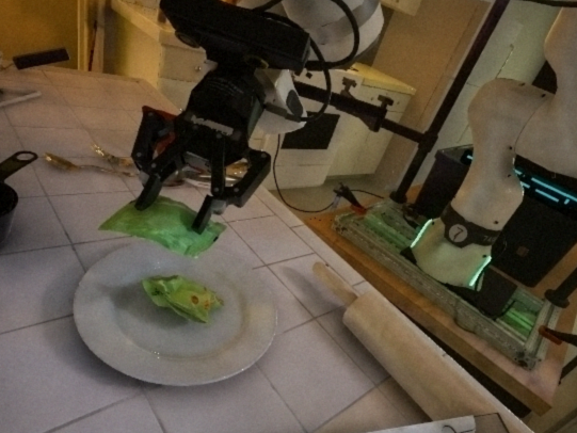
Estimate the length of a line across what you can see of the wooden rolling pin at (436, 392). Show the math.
Physical size ~ 5.7 cm
Endpoints: (422, 408), (458, 371)
Size in the image = sqrt((458 - 422)**2 + (408 - 371)**2) = 52 px
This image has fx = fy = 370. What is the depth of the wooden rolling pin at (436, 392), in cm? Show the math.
Distance = focal length * physical size / size in the image = 370 * 5.7 / 52 = 40.6 cm
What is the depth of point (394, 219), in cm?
103.0
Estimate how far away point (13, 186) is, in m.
0.51
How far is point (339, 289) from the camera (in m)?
0.50
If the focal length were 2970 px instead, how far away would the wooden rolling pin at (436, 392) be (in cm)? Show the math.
Distance = focal length * physical size / size in the image = 2970 * 5.7 / 52 = 325.6 cm
